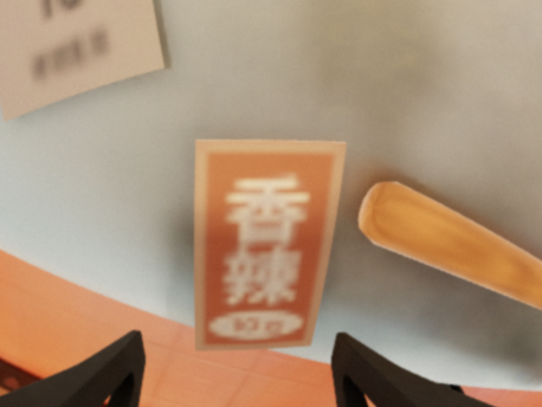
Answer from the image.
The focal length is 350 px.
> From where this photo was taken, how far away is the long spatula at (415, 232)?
9.7 centimeters
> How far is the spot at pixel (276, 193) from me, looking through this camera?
11.3 centimeters
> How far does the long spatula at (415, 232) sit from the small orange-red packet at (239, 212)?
5.6 centimeters
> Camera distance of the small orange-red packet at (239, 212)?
11.4 centimeters
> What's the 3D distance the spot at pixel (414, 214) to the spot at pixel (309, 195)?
3.5 centimeters
